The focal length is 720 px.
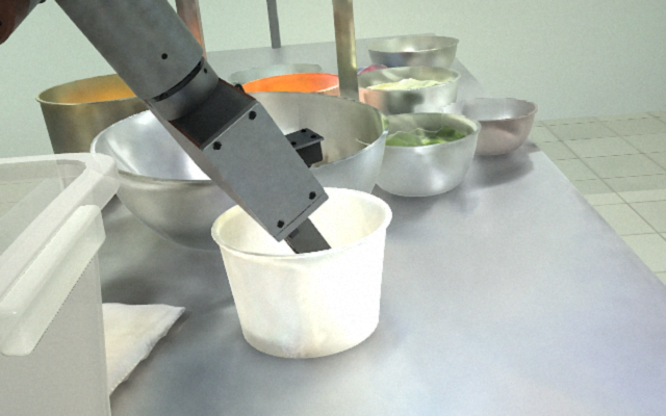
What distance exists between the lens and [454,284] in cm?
64.3

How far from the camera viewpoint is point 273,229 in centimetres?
44.9

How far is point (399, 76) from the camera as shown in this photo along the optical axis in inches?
44.93

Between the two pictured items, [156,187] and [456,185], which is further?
[456,185]

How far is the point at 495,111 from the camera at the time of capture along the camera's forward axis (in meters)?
1.05

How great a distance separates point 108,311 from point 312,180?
267 mm

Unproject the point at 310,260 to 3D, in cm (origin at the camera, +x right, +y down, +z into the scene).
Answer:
(-1.6, 3.7, 51.2)

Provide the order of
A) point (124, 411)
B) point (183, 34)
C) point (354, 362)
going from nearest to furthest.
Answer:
point (183, 34)
point (124, 411)
point (354, 362)

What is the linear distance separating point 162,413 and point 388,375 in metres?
0.16

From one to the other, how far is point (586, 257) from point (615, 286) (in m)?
0.06

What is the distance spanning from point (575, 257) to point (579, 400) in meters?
0.22

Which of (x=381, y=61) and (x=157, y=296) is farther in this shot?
(x=381, y=61)

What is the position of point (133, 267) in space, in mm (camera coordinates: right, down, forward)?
(-202, 61, 733)

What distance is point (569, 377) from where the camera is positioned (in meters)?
0.50

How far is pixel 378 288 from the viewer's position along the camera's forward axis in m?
0.57

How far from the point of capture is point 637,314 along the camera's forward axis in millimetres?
571

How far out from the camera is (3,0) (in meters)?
0.33

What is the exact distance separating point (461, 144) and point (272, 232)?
417 millimetres

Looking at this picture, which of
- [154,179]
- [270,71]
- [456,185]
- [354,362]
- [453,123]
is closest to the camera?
[354,362]

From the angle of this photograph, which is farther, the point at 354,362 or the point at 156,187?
the point at 156,187

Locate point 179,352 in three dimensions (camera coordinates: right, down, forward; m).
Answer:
(-0.122, 0.115, 0.576)

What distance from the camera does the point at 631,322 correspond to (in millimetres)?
560

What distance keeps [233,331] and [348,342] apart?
10.3 cm
